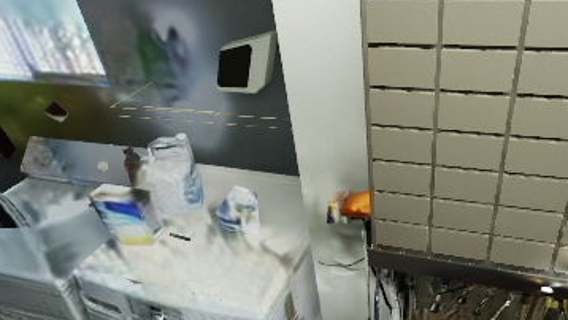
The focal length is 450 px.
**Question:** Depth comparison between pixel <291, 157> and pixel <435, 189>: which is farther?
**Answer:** Pixel <291, 157>.

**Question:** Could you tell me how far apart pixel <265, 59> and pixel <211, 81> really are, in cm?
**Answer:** 35 cm.

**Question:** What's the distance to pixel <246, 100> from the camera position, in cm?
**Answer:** 198 cm.

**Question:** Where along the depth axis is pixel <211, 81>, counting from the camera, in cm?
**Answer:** 200 cm.

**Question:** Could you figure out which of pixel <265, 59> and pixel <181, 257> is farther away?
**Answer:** Pixel <265, 59>.

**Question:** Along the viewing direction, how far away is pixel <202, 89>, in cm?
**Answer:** 205 cm.

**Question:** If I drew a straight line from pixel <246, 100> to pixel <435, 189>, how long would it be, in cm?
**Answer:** 152 cm.

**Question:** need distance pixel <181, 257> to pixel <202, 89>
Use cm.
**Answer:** 85 cm.

